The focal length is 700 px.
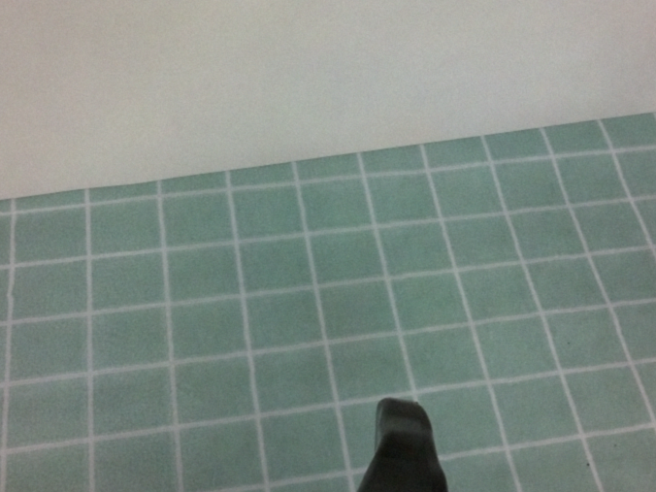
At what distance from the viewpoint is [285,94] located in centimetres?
43.2

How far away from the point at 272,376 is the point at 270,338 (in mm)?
24

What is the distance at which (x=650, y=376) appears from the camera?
0.445 m

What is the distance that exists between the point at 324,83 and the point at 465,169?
13.4 cm

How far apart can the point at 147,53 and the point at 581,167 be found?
0.319 metres

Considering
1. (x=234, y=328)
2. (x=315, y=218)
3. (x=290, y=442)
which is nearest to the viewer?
(x=290, y=442)

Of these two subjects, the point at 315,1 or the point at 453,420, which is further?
the point at 453,420

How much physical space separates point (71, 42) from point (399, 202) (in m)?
0.238

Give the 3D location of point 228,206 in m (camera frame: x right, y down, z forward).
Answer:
(-0.068, -0.027, 0.475)

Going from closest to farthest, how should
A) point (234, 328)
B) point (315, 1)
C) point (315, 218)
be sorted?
point (315, 1) < point (234, 328) < point (315, 218)

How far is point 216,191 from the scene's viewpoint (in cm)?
47.9

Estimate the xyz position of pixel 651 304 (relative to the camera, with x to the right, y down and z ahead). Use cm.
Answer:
(21.4, 3.8, 46.8)

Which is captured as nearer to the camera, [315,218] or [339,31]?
[339,31]

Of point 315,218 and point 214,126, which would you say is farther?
point 315,218

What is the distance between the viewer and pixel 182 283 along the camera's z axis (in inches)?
17.62

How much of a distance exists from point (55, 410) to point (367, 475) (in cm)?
36.3

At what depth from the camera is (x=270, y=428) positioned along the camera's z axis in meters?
0.409

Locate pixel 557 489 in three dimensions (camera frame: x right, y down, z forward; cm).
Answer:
(13.2, 14.0, 40.6)

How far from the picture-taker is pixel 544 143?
52.2 cm

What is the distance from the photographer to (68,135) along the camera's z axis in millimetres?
420

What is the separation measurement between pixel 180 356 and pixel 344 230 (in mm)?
138

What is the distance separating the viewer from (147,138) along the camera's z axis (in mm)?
439

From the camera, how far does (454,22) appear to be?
16.11 inches
